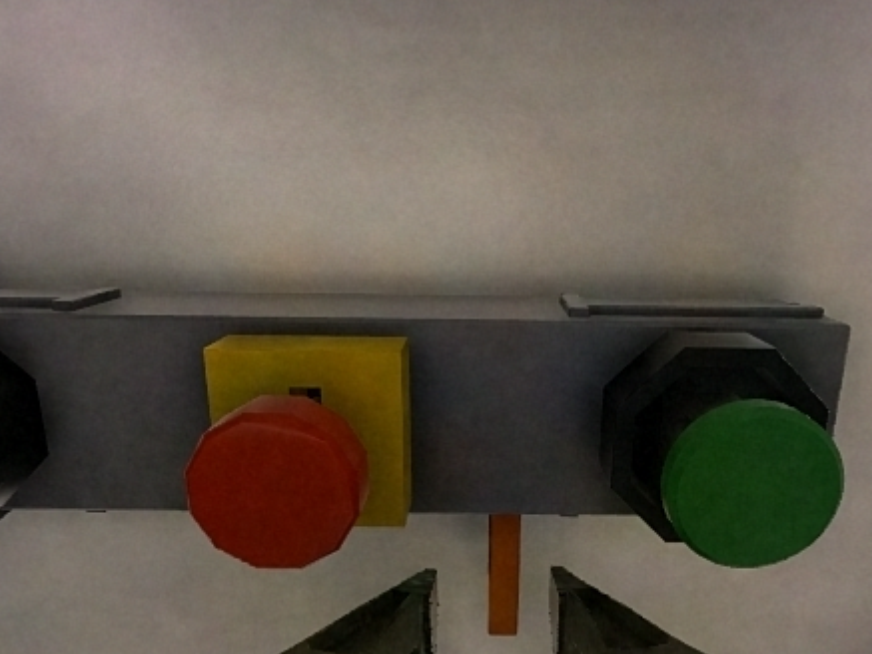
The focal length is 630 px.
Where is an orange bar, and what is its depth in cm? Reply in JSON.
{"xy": [497, 523], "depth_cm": 15.8}
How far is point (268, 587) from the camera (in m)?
0.20
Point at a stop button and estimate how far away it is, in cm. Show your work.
Location: (312, 465)
Edges: (204, 534), (355, 434)
Apparent size = √((355 - 204)² + (534 - 434)²) = 181 px
True size ≈ 3.1 cm
Distance from the camera = focal length × true size / apparent size = 630 × 3.1 / 181 = 10.8 cm
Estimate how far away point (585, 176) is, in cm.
16.7
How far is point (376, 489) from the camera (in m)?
0.14
